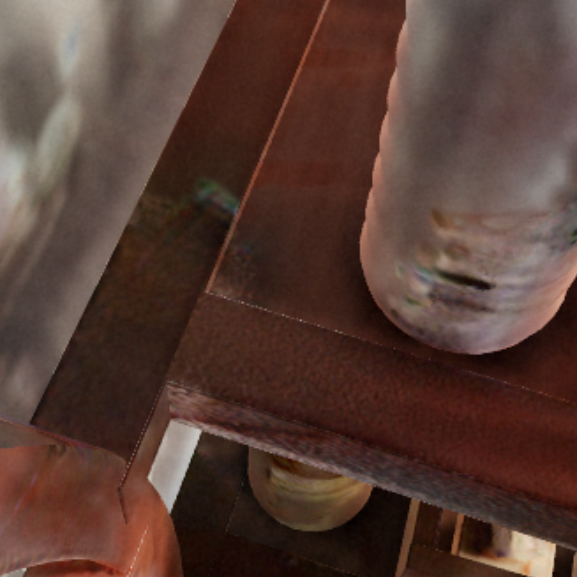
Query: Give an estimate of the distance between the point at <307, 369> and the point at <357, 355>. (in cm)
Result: 1.4 centimeters
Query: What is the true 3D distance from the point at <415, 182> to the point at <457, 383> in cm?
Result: 6.8 centimeters
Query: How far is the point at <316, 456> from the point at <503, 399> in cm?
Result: 5.3 centimeters
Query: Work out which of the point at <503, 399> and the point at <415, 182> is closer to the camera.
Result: the point at <415, 182>
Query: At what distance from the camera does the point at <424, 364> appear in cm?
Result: 29.0 centimeters
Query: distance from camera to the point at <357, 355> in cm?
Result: 29.0 centimeters
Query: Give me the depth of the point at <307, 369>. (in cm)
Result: 28.7 centimeters
